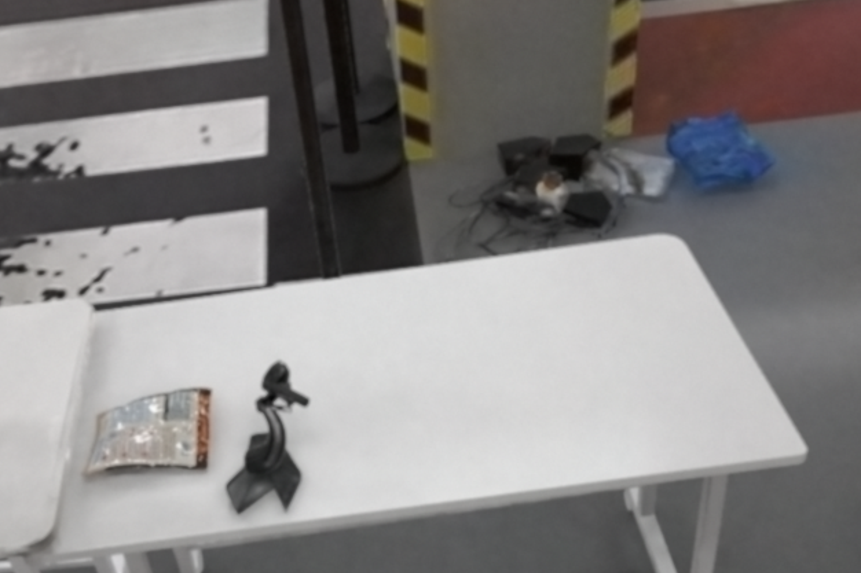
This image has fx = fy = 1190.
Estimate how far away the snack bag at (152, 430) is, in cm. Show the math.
True size ≈ 19.8 cm
Endpoints: (95, 433), (210, 428)
Size in pixels = √((210 − 95)² + (433 − 428)²) = 115 px
Distance = focal length × true size ÷ size in pixels = 1190 × 19.8 ÷ 115 = 204.9 cm
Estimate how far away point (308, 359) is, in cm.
205.2
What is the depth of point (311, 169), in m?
2.96
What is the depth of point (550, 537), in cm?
262.5
